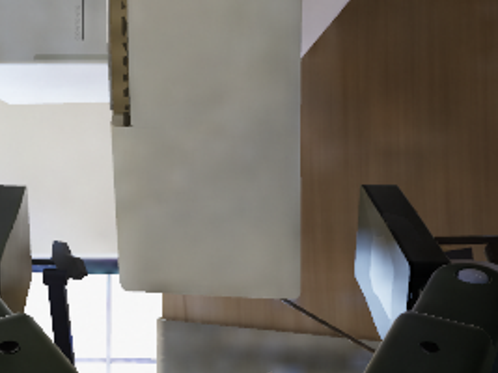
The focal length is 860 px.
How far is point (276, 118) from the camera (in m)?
0.180
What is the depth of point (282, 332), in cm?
132.3
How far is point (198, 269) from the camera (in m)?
0.192
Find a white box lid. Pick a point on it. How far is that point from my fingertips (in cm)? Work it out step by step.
Where the fingertips would meet: pixel (193, 219), depth ≈ 18.5 cm
White box lid: pixel (239, 97), depth ≈ 17.9 cm
Ahead = object depth − fingertip depth = 17.9 − 18.5 = -0.6 cm
Right of the fingertips ≈ 0.9 cm
Down from the fingertips ≈ -2.6 cm
Total distance = √(ahead² + right² + down²) = √((-0.6)² + 0.9² + (-2.6)²) = 2.8 cm
